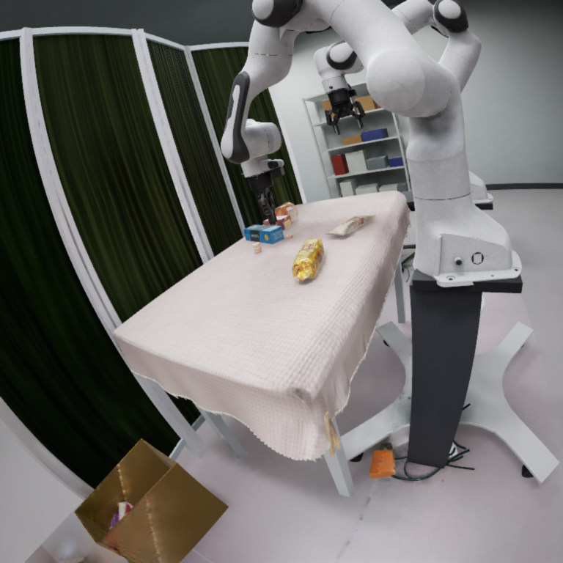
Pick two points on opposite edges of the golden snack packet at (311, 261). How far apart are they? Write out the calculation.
Actual size ≈ 5.8 cm
Opposite edges: (297, 254), (319, 265)
Size in the image = √((319 − 297)² + (265 − 254)²) = 25 px
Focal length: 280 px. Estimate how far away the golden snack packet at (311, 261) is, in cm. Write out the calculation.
Depth = focal length × actual size ÷ size in the image = 280 × 5.8 ÷ 25 = 65.0 cm
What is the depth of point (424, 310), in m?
0.492
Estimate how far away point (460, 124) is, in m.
0.353
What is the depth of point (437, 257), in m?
0.426
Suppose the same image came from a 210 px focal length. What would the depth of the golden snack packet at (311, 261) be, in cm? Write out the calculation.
Depth = focal length × actual size ÷ size in the image = 210 × 5.8 ÷ 25 = 48.7 cm
